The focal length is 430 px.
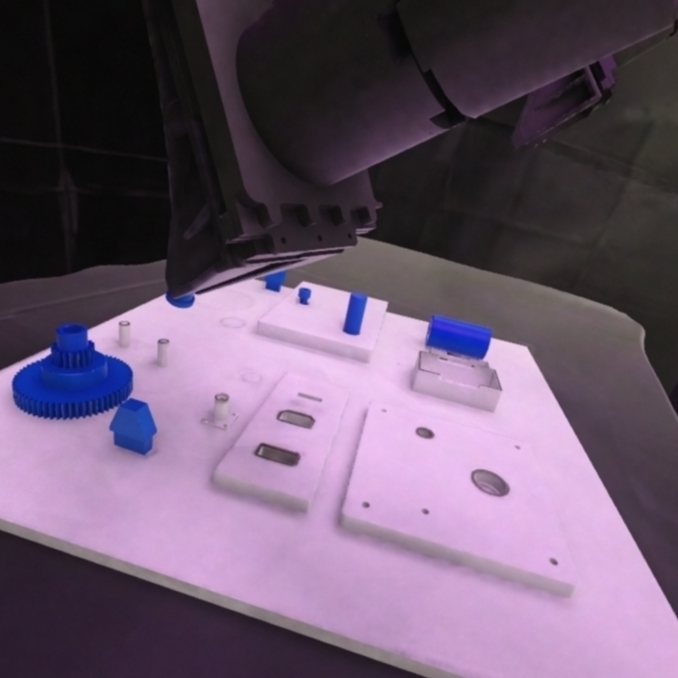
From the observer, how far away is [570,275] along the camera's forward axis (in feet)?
4.23

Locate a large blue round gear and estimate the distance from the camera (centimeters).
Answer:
(71,395), 23.9 centimeters

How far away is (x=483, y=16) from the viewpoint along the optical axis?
0.09 metres

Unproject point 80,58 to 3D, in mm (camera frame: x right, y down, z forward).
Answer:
(-504, -547, 821)

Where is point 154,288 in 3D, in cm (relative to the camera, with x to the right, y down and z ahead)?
(-19.8, -5.4, 45.4)

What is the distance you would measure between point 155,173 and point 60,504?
1.02 meters

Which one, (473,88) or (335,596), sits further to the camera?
(335,596)

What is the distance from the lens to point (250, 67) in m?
0.13

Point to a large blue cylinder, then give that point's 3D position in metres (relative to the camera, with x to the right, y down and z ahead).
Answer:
(469,342), at (0.126, 0.003, 0.413)

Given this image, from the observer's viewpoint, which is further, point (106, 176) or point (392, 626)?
point (106, 176)

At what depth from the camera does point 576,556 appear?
21.7 cm

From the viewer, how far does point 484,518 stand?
21.6cm

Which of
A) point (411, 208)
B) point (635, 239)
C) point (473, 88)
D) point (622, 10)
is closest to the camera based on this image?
point (622, 10)

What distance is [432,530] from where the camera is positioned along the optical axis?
0.664 feet

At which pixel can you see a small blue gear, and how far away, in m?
(73, 339), 0.239 m

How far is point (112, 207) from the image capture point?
37.90 inches

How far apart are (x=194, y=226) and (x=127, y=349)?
183 mm

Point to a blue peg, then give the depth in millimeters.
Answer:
(358,309), 381 millimeters

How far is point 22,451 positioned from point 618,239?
1415 mm

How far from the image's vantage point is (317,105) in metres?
0.12

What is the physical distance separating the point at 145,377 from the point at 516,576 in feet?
0.80
